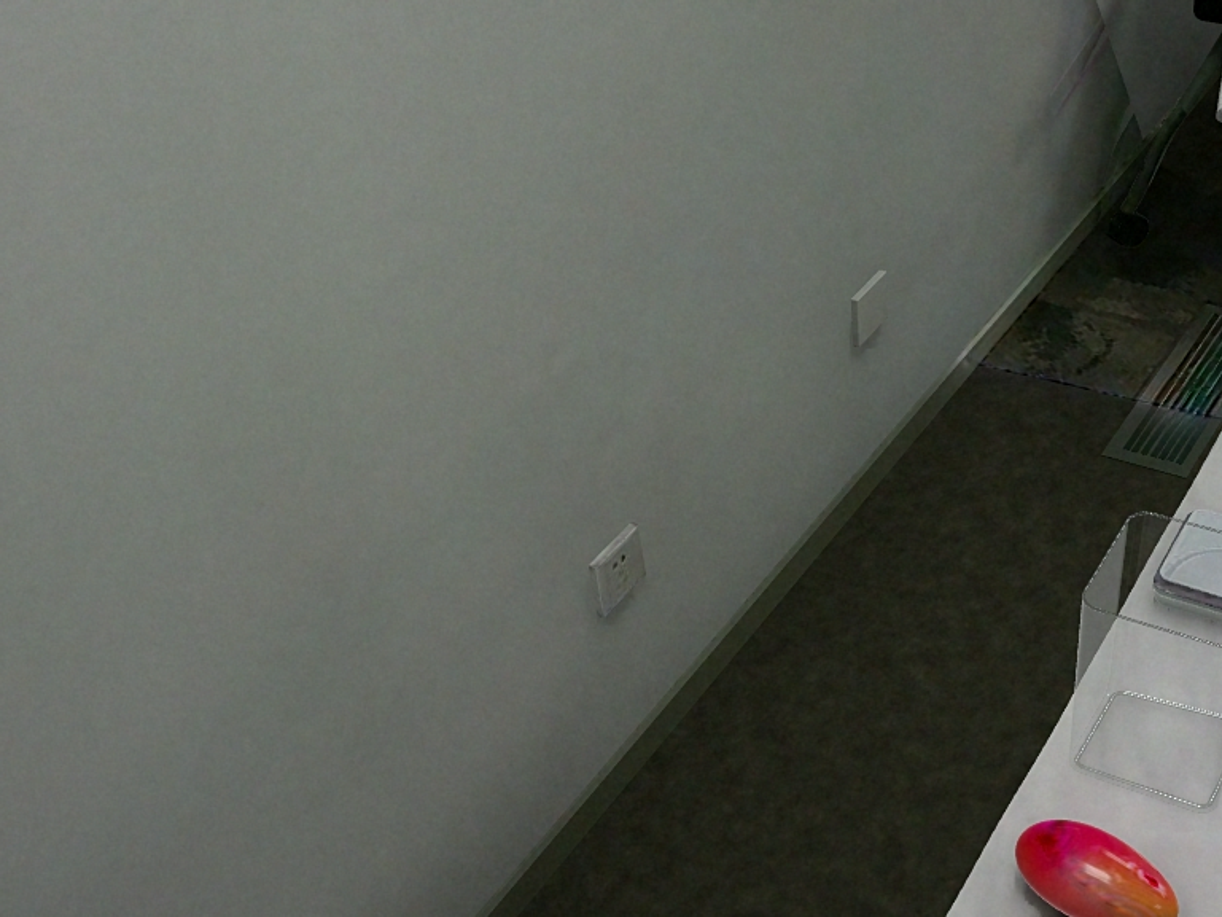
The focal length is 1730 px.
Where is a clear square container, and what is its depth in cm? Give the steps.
Pixel: (1138, 704)
Opposite edges: (1144, 795), (1192, 522)
Span in pixels = √((1192 − 1144)² + (795 − 522)²) = 277 px
Physical span ≈ 20.4 cm
Depth = focal length × physical span / span in pixels = 1730 × 20.4 / 277 = 127.4 cm
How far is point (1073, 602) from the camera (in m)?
2.523
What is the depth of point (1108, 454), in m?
2.798
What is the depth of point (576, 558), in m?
2.039
